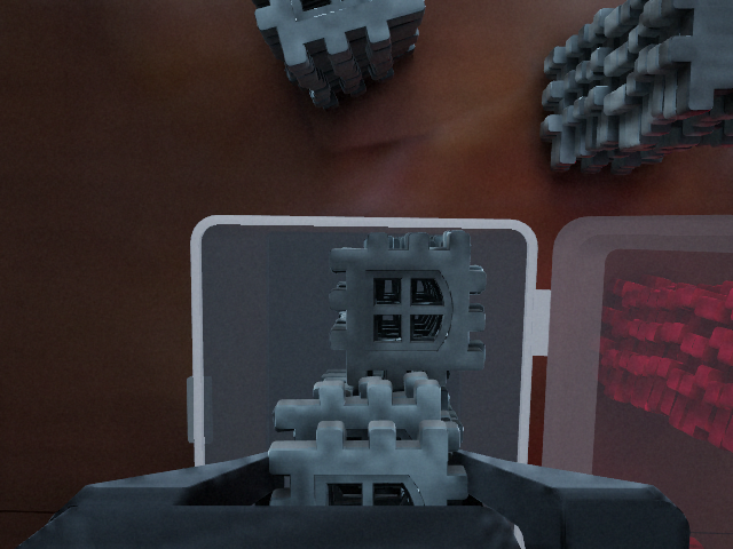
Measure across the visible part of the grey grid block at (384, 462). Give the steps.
Real size ≈ 4.8 cm
Edges: (269, 462), (447, 462)
Size in the image = 447 - 269 = 178 px
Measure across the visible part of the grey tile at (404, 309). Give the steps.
Real size ≈ 5.2 cm
Edges: (331, 309), (479, 309)
Size in the image = 479 - 331 = 148 px
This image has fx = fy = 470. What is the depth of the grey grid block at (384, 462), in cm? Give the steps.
Depth = focal length · real size / size in the image = 470 · 4.8 / 178 = 12.7 cm
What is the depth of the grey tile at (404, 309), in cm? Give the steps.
Depth = focal length · real size / size in the image = 470 · 5.2 / 148 = 16.5 cm
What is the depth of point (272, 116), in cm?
21.7
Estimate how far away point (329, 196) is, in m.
0.220
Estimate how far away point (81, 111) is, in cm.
21.8
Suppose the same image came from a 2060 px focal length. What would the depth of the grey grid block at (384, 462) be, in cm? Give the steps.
Depth = focal length · real size / size in the image = 2060 · 4.8 / 178 = 55.6 cm
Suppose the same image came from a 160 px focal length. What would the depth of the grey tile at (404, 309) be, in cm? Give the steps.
Depth = focal length · real size / size in the image = 160 · 5.2 / 148 = 5.6 cm
